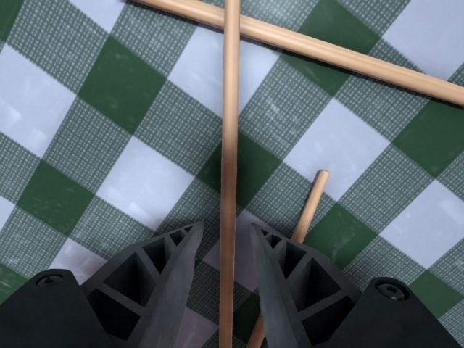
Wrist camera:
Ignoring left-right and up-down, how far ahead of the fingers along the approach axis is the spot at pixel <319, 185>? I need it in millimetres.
5 millimetres
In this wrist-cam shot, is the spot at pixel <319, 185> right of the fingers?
yes
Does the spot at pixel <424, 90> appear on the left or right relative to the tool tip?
right
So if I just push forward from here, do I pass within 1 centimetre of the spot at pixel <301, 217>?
no
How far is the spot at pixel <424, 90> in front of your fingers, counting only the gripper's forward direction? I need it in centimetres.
0.5 centimetres
